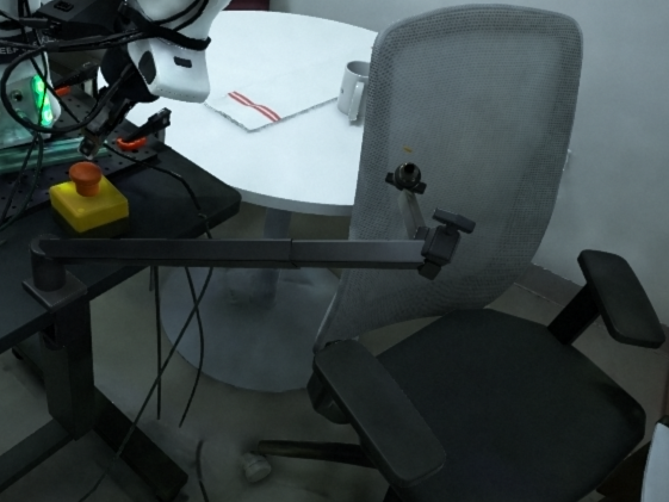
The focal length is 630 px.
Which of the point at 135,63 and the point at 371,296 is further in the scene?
the point at 371,296

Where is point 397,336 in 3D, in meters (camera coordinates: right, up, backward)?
(0.180, -0.254, -1.945)

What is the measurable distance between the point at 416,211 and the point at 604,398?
0.84m

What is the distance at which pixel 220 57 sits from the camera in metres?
1.47

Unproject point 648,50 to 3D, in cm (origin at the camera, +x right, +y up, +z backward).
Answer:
(79.8, 52.0, -172.9)

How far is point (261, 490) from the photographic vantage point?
1.48 m

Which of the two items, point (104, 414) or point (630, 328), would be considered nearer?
point (630, 328)

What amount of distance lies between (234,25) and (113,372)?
97.3 cm

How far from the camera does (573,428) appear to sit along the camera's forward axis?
121.8 cm

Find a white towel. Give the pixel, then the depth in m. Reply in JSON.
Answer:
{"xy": [245, 105], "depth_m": 1.304}

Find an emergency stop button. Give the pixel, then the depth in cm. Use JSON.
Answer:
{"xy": [95, 196], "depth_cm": 77.7}

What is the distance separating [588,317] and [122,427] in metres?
1.01

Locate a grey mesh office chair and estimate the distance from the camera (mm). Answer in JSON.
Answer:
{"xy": [484, 91], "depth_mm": 1085}

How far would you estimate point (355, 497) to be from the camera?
1.52 metres

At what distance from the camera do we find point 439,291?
1361 millimetres

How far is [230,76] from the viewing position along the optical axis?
4.615 feet

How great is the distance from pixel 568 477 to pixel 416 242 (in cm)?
78.3

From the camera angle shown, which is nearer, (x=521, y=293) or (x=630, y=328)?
(x=630, y=328)

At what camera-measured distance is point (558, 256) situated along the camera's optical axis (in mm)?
2142

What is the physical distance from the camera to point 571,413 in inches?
48.98
